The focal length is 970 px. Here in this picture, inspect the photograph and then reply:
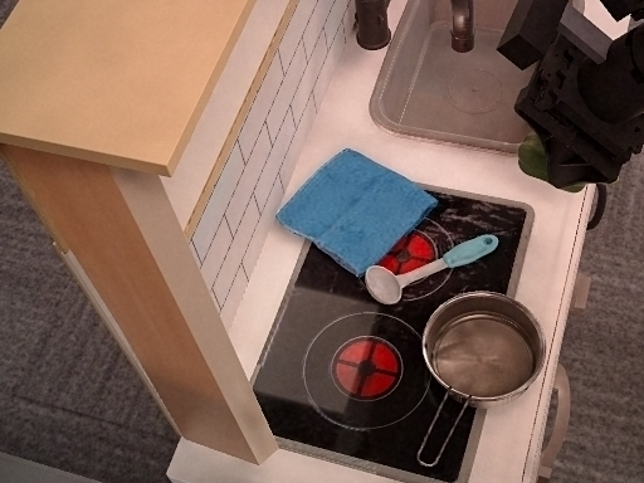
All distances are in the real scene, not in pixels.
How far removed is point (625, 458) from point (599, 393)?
105 millimetres

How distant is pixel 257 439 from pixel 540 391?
0.234 m

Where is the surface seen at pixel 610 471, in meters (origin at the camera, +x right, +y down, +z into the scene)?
(0.413, 0.329, 1.395)

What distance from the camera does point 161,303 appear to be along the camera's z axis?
570 mm

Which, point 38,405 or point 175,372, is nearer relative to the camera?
point 175,372

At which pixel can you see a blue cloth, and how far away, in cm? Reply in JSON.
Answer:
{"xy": [367, 222], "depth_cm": 89.0}

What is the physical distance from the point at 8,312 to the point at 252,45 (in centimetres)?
118.8

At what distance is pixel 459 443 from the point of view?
0.775 metres

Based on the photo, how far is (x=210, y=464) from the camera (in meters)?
0.794

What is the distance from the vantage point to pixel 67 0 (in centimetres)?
47.4

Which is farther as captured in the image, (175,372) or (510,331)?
(510,331)

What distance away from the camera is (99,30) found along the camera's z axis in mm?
460

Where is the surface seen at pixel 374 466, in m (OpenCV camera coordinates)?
(0.041, 0.178, 0.773)

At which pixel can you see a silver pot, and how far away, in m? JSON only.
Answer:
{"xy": [468, 345], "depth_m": 0.818}

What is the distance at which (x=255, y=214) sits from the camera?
0.865 metres

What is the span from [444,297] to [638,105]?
0.241 m

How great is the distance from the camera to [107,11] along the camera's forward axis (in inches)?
18.35

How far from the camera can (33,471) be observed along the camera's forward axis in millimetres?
519

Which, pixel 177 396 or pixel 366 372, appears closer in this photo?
pixel 177 396
